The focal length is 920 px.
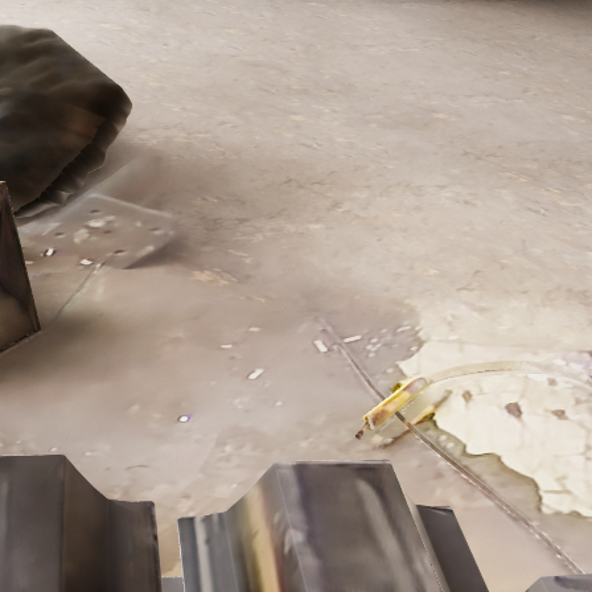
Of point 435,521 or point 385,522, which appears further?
point 435,521

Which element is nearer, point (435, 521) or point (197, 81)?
point (435, 521)

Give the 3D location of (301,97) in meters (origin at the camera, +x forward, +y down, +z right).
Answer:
(2.483, -0.529, 0.016)

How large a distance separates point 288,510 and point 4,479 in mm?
211

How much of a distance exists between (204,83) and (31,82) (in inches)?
30.70

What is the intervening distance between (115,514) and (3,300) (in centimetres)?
72.1

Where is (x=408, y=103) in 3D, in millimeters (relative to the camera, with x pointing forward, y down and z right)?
(2509, -517, 305)

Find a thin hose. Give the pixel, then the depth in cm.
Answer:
[587,378], 137.8 cm

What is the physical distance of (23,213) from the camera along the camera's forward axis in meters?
1.658

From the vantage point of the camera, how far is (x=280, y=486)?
0.700m

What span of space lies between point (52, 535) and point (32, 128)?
3.952 ft

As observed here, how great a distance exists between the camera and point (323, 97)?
249.9cm

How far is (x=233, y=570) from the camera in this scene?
0.689 meters

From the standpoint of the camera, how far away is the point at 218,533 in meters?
0.723

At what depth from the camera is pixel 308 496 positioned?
69.5 centimetres

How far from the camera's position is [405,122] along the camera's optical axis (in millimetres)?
2377

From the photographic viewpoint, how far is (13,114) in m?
1.690
